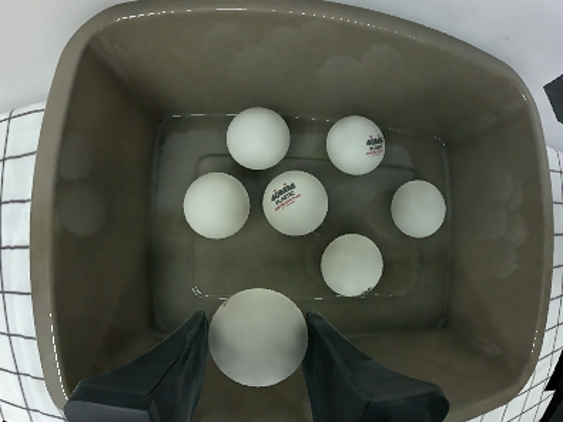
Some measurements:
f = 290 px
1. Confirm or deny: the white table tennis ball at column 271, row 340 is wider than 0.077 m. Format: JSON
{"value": false}
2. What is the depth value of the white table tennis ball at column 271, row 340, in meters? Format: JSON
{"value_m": 0.095}
